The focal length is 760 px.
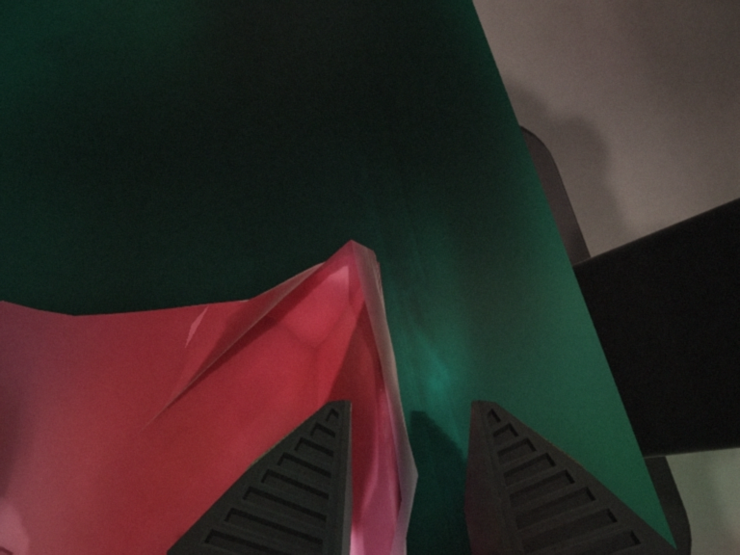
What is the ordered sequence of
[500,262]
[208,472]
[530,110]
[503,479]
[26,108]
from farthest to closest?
[530,110], [500,262], [26,108], [208,472], [503,479]

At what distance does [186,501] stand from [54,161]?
9.3cm

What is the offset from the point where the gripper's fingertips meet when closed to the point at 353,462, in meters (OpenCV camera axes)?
(-0.012, 0.008, 0.032)

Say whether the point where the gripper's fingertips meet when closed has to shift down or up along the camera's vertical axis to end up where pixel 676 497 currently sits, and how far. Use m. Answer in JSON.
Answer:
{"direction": "down", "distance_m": 0.221}

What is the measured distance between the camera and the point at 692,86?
1.743 metres

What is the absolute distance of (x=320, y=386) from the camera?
196 mm

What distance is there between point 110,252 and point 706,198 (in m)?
1.663

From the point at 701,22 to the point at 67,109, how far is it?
195.0cm

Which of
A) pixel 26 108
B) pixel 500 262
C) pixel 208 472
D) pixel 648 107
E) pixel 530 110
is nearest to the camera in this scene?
pixel 208 472

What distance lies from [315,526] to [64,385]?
6.5 cm

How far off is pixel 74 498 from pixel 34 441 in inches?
0.52

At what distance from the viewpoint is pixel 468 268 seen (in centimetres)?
25.3

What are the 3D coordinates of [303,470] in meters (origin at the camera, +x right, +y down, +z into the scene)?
(-0.011, 0.032, 0.129)

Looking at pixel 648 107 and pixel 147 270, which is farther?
pixel 648 107

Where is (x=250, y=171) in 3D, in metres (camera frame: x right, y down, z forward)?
(-0.035, -0.031, 0.221)

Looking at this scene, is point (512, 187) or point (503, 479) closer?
point (503, 479)

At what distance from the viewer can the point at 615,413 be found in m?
0.268

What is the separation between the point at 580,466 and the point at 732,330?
389 mm

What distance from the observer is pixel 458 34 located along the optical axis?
0.926ft

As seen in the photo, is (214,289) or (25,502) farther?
(214,289)

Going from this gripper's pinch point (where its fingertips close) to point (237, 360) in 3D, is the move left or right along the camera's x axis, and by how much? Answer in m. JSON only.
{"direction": "left", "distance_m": 0.041}

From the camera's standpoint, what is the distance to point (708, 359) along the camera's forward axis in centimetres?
48.6

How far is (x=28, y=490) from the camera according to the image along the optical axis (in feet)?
0.459

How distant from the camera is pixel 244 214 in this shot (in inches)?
8.52

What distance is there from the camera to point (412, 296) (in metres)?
0.238

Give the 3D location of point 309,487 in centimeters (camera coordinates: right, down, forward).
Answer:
(-1.0, 3.4, 12.4)

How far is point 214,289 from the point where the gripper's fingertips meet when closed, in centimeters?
8.2
